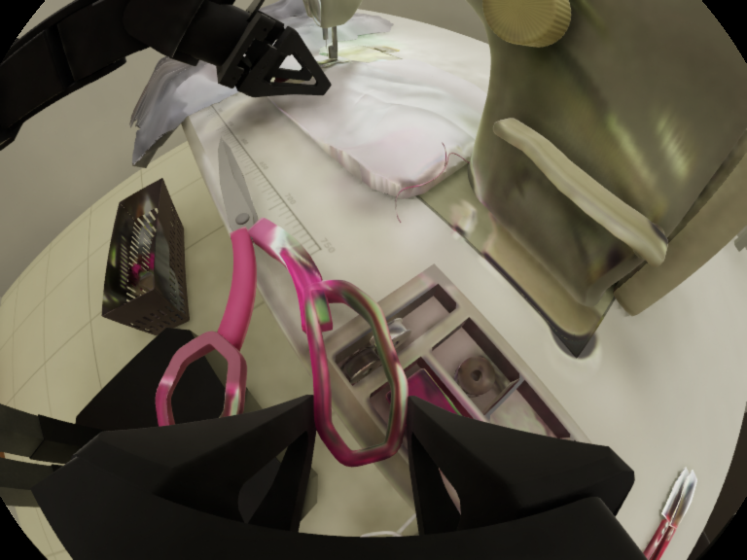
Input: Current distance from fingertips to the bobbin seen at <486, 382>? Use m. Reply in plain English.
Output: About 0.074 metres from the bobbin seen at <486, 382>.
